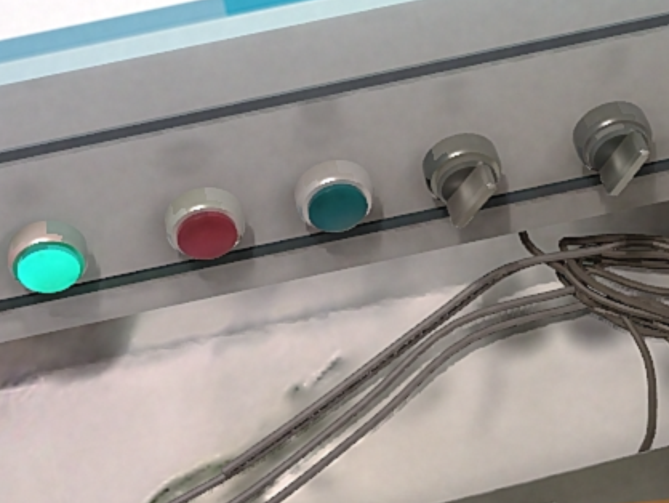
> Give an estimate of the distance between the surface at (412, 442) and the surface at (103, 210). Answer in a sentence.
The 3D distance between the surface at (412, 442) and the surface at (103, 210) comes to 15.3 centimeters.
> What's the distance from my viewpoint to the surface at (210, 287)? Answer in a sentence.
From the look of it, the surface at (210, 287) is 64.7 centimeters from the camera.
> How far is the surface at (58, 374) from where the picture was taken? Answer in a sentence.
The surface at (58, 374) appears at a camera distance of 68.9 centimeters.
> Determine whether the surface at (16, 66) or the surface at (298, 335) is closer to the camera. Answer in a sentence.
Of the surface at (16, 66) and the surface at (298, 335), the lower depth value goes to the surface at (16, 66).
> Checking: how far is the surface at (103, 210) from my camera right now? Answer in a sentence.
The camera sees the surface at (103, 210) at a depth of 60.9 centimeters.
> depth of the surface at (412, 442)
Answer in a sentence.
The photo places the surface at (412, 442) at a depth of 65.5 centimeters.
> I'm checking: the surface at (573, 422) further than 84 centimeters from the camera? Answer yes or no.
no
